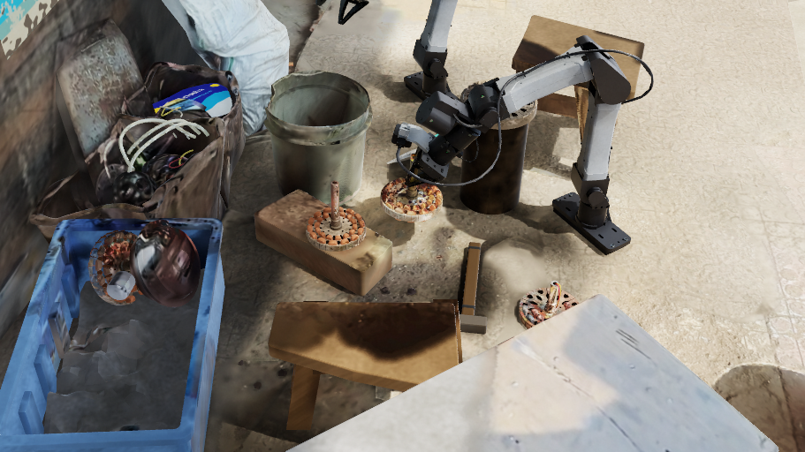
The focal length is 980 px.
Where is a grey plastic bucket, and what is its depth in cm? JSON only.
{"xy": [315, 148], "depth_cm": 207.1}
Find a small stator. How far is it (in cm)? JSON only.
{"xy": [408, 205], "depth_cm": 204.1}
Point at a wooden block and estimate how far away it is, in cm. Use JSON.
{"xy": [344, 270], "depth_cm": 197.3}
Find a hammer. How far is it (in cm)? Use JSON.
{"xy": [471, 273], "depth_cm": 203.0}
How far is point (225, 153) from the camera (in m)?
2.164
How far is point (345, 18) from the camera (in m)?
2.249
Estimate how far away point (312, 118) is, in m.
2.272
